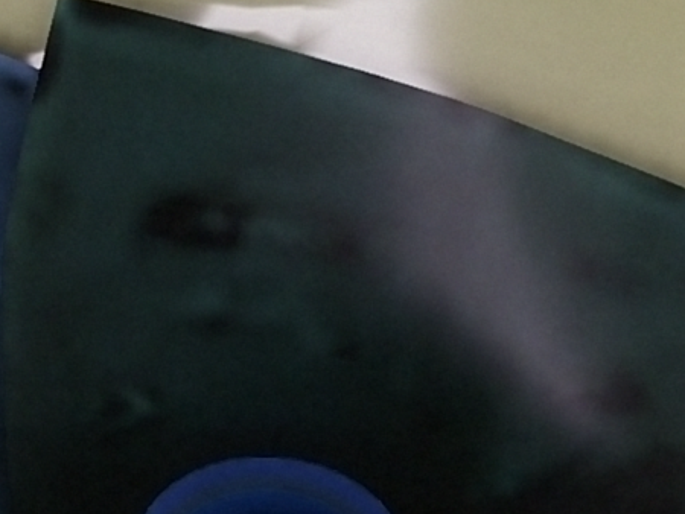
Seen from the camera, pixel (204, 310) lies at a depth of 0.117m.
Seen from the camera, pixel (19, 418) lies at a depth of 0.120m.
Seen from the camera, pixel (335, 192) lies at a depth of 0.112m.
